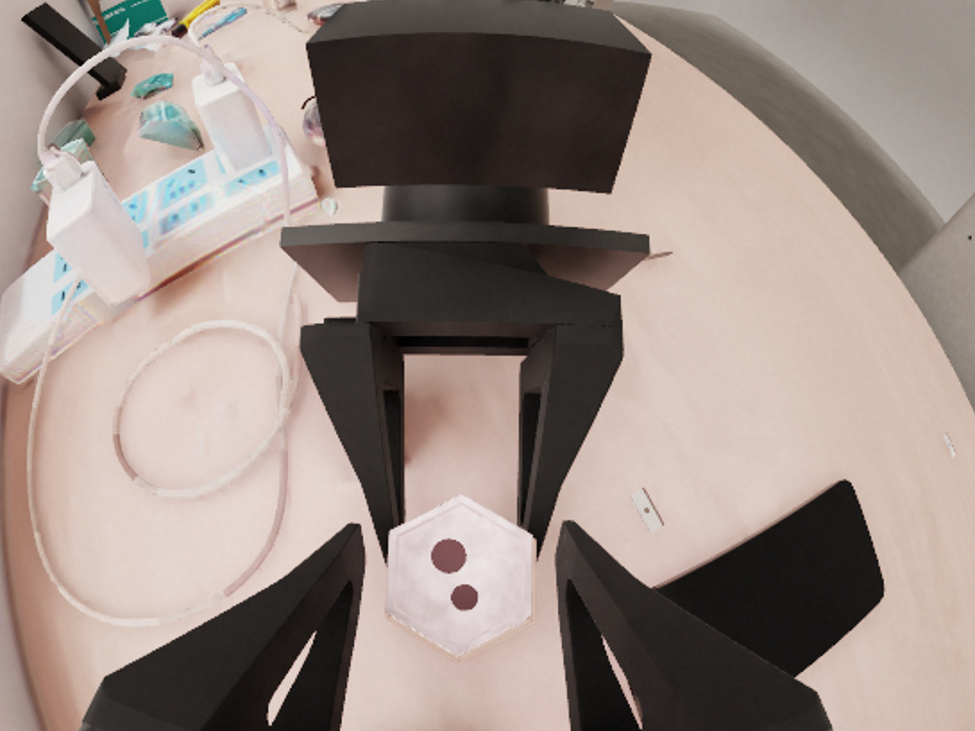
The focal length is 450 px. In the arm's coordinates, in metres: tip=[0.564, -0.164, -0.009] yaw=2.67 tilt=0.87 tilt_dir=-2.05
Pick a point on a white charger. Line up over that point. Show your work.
White charger: pixel (88, 238)
Going straight down, the gripper lands at: (459, 544)
Offset right in the picture ≈ -0.165 m
Offset up in the picture ≈ 0.102 m
Picture right, in the arm's axes = (cos(yaw), sin(yaw)) = (cos(2.67), sin(2.67)) = (-0.891, 0.454)
Picture up, in the arm's axes = (-sin(yaw), cos(yaw)) = (-0.454, -0.891)
Move = offset right × picture right + offset up × picture up = -0.165 × (-0.891, 0.454) + 0.102 × (-0.454, -0.891) = (0.101, -0.166) m
New position = tip + move = (0.564, -0.164) + (0.101, -0.166) = (0.665, -0.330) m
Length of the move = √(0.101² + (-0.166)²) = 0.194 m
Already lined up (within 0.02 m)? 0.194 ≥ 0.02, so no
